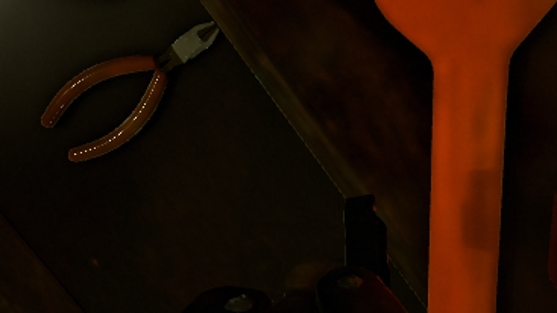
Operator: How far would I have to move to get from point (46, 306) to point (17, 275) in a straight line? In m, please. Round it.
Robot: I'd say 0.03 metres.
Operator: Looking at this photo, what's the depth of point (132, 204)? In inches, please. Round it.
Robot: That's 19 inches.
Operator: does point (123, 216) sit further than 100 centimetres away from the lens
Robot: No
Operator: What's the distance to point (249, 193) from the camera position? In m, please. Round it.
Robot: Looks like 0.49 metres.
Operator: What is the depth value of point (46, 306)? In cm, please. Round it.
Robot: Close to 52 centimetres.
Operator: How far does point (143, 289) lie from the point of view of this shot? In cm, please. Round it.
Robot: Point (143, 289) sits about 51 centimetres away.
